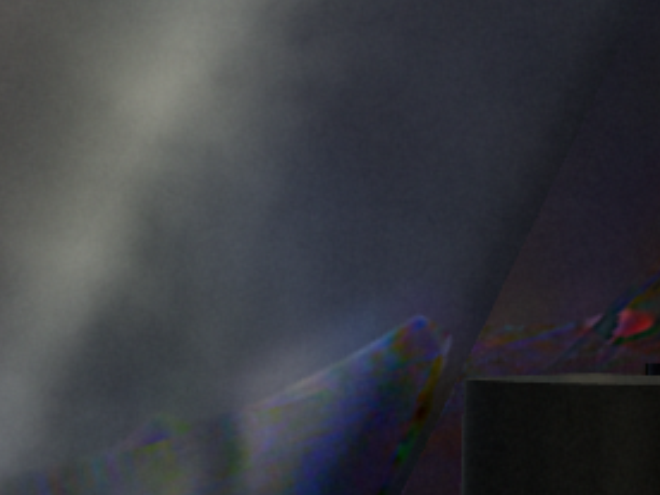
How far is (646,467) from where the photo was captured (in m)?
0.045

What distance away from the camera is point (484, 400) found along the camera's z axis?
0.048m

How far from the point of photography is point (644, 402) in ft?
0.149

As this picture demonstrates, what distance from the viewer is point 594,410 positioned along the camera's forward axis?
45 mm
